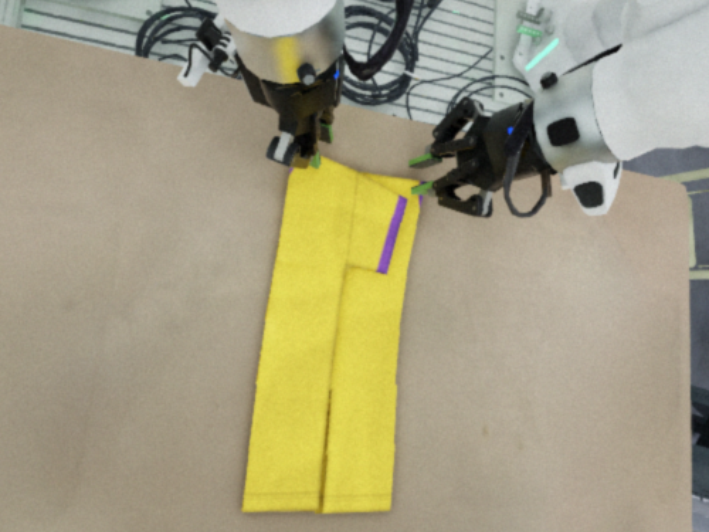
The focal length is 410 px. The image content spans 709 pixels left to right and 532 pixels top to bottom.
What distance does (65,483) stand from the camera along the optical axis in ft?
1.38

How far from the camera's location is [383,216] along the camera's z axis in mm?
536

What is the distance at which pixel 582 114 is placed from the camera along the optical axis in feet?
1.10

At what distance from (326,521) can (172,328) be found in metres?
0.29

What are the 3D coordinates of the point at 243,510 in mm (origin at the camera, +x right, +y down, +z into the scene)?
(-125, 272, 466)

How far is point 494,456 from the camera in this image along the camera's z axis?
0.57 metres

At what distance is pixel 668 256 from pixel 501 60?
1.476ft

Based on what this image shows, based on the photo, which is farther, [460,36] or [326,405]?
[460,36]

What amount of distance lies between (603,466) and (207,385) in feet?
1.88

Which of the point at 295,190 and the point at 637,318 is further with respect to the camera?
the point at 637,318

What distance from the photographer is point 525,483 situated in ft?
1.92

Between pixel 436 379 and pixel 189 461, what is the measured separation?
1.031ft

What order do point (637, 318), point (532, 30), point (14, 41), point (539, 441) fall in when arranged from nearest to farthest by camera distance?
point (14, 41) < point (539, 441) < point (637, 318) < point (532, 30)

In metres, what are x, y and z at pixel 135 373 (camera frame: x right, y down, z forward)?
(-0.242, 0.118, 0.448)

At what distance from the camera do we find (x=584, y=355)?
0.63m

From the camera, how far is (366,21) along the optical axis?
0.70m

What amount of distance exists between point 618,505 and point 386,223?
537mm

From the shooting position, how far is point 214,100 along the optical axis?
0.49 metres

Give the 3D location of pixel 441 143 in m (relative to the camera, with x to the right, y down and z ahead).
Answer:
(0.101, -0.144, 0.482)

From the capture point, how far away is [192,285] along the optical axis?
1.549ft

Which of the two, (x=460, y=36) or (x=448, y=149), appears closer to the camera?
(x=448, y=149)

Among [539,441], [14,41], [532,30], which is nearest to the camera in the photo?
[14,41]

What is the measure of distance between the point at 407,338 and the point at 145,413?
32.2 cm
